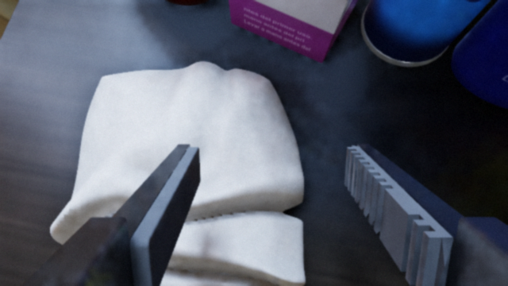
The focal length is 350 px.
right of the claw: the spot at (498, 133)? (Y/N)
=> Y
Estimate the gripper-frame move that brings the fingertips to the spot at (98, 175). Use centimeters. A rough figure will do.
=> 6 centimetres left, 1 centimetre down and 2 centimetres forward
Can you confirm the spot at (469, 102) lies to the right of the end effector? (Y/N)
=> Y
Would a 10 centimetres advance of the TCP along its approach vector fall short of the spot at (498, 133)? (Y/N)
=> N
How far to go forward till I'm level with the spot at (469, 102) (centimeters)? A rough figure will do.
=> Approx. 6 centimetres
